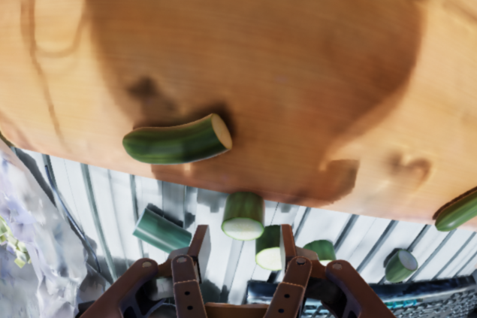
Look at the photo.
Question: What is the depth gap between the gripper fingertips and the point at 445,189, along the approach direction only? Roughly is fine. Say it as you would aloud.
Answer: Two centimetres.

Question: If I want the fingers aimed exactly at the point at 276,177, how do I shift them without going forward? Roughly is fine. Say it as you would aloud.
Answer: Right by two centimetres, then up by four centimetres.

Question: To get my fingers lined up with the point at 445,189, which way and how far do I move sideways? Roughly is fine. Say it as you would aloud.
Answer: Right by seventeen centimetres.

